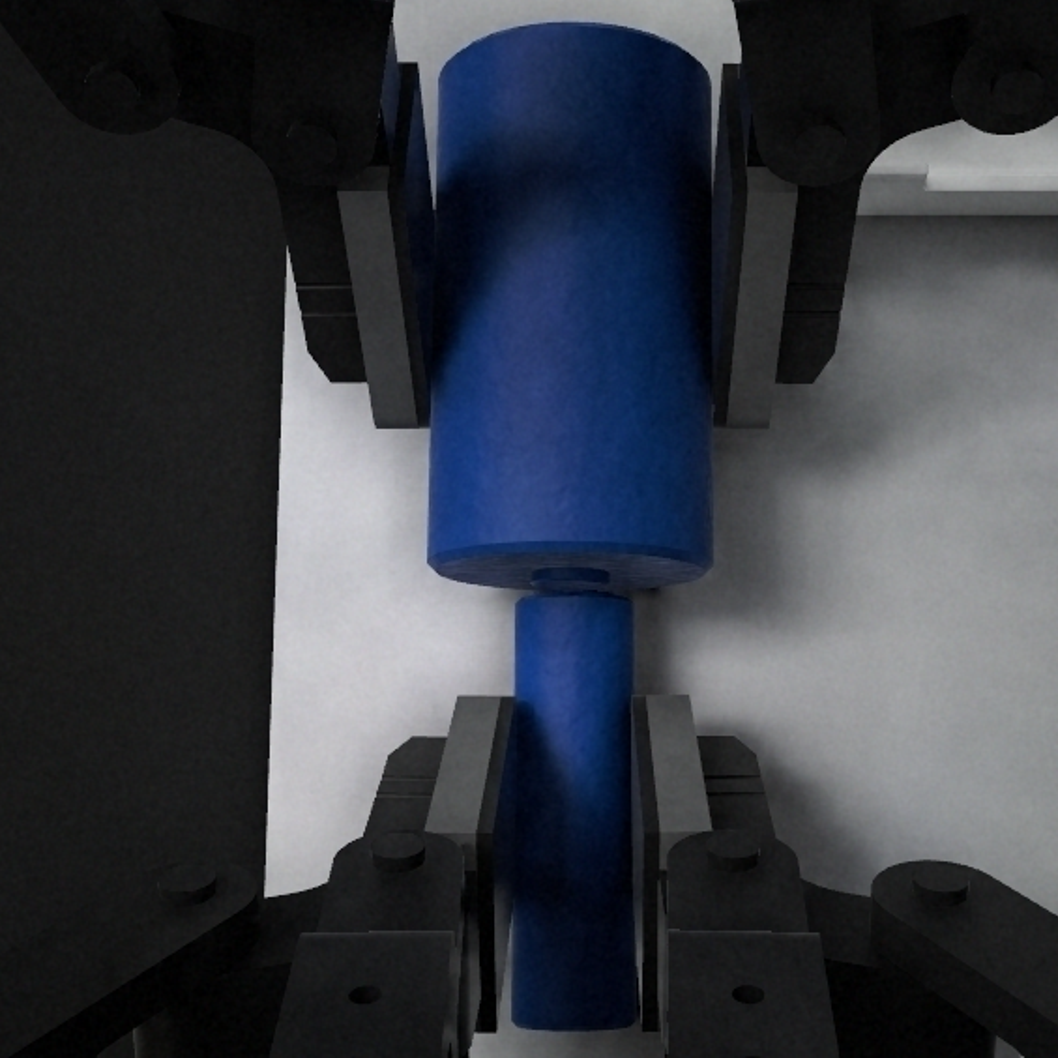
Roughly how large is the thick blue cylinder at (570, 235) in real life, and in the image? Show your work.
Real span ≈ 6.3 cm
Endpoints: (570, 22), (570, 591)
Span in pixels = 591 − 22 = 569 px
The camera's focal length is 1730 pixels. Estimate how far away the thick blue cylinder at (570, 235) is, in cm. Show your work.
Distance = focal length × real span ÷ span in pixels = 1730 × 6.3 ÷ 569 = 19.2 cm
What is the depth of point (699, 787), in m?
0.175
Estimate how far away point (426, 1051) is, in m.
0.121
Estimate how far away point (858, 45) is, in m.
0.160
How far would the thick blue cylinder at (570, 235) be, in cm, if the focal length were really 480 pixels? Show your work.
Distance = focal length × real span ÷ span in pixels = 480 × 6.3 ÷ 569 = 5.3 cm
